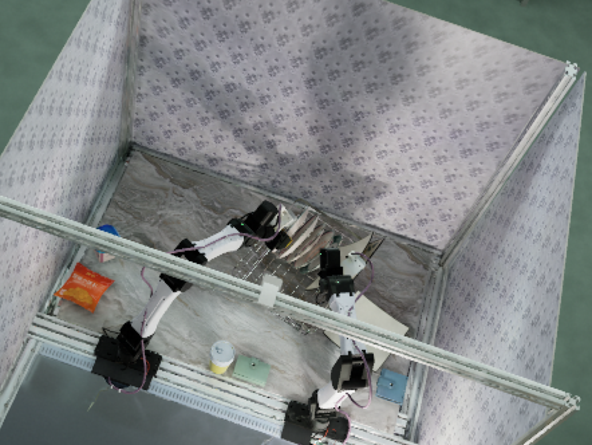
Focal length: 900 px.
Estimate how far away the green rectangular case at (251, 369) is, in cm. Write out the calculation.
Physical size ≈ 10.4 cm
Opposite edges: (235, 364), (267, 375)
Apparent size = √((267 - 235)² + (375 - 364)²) = 34 px
Depth = focal length × physical size / apparent size = 900 × 10.4 / 34 = 275.3 cm
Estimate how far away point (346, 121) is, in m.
2.791
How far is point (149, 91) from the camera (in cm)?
294.1
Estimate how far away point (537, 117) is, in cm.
249.0
